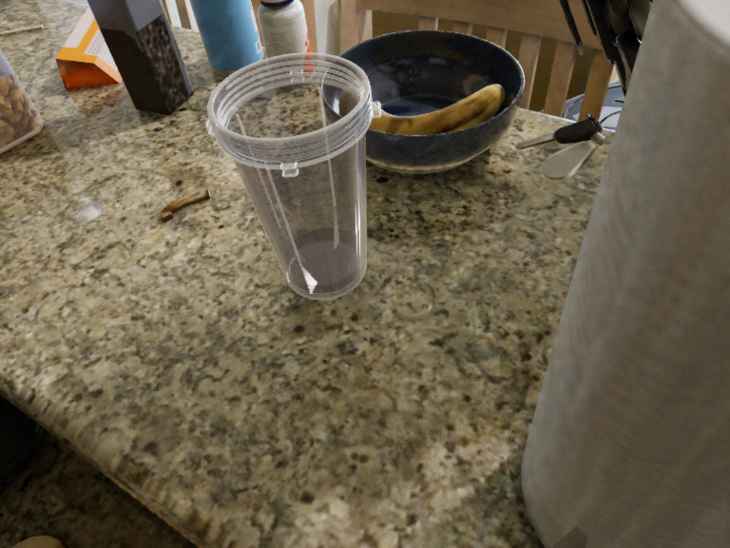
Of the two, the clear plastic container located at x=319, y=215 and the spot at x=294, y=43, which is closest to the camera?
clear plastic container located at x=319, y=215
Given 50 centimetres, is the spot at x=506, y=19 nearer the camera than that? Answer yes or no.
No.
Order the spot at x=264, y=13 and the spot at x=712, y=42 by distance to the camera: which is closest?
spot at x=712, y=42
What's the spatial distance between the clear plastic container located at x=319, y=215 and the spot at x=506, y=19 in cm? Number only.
45.5
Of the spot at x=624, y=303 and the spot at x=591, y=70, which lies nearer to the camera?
spot at x=624, y=303
